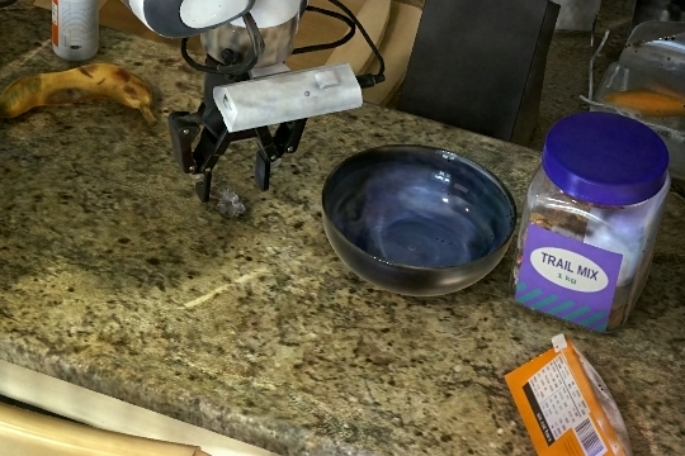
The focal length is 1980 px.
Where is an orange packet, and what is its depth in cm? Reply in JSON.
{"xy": [570, 390], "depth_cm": 176.0}
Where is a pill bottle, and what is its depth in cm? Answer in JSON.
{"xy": [81, 20], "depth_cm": 212.2}
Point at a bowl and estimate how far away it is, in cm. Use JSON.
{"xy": [420, 224], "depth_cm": 196.4}
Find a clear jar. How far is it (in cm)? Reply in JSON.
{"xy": [585, 285], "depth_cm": 183.8}
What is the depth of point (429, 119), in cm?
211.8
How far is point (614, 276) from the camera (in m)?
1.819
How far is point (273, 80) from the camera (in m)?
1.796
